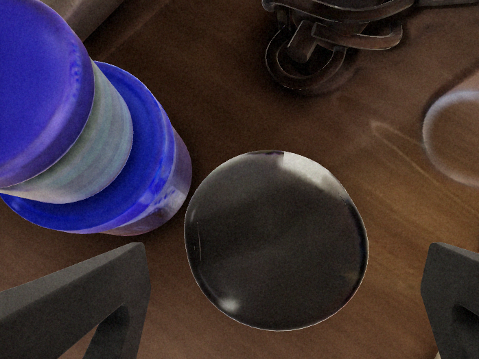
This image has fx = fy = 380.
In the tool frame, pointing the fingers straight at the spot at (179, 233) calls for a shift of 54 mm left and 60 mm down.
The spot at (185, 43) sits 239 mm from the camera.
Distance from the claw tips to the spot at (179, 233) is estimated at 140 mm.
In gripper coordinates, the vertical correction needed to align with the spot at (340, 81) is 16 mm up.
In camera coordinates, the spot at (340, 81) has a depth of 234 mm.
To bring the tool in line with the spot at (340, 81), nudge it right.
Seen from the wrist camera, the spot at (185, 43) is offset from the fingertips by 54 mm left.
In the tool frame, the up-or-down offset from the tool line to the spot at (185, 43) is 37 mm up.
